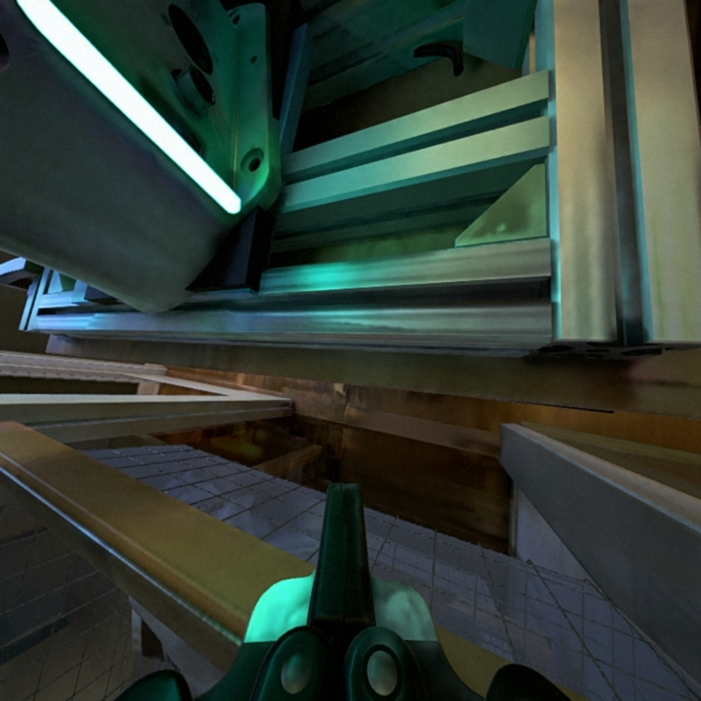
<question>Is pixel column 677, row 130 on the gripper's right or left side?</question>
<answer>right</answer>
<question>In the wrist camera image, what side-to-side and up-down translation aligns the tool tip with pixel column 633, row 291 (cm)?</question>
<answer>10.1 right, 7.3 up</answer>
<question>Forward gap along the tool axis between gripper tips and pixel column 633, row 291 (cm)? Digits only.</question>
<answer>1.3</answer>
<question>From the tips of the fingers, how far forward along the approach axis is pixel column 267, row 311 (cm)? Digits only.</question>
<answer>5.9</answer>
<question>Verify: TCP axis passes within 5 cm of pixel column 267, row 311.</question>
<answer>no</answer>
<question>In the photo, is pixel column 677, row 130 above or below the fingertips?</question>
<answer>above</answer>
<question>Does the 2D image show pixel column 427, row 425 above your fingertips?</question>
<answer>yes</answer>
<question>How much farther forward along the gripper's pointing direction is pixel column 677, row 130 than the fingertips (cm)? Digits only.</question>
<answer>1.5</answer>
